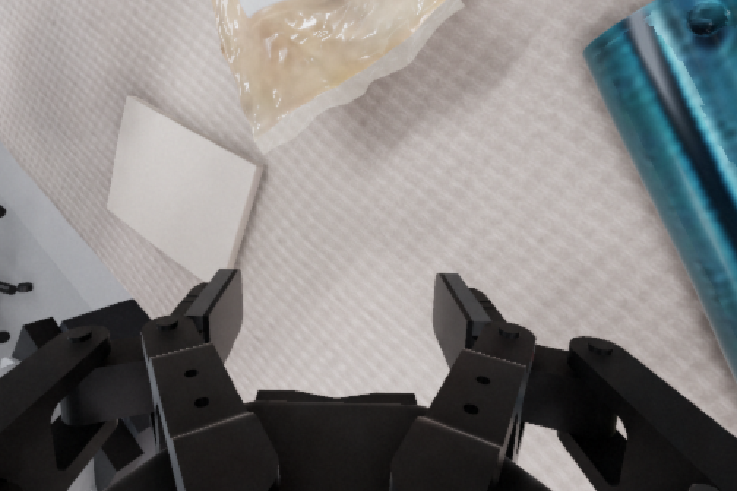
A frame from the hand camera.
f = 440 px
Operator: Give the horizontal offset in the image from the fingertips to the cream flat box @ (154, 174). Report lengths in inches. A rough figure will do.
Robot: left 6 in
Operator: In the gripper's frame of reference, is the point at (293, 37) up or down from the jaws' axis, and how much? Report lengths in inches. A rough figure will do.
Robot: up 4 in
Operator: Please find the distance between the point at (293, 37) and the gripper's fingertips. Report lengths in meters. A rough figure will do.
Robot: 0.11 m
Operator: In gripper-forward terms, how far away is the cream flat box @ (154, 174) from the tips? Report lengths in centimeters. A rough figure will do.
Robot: 19 cm
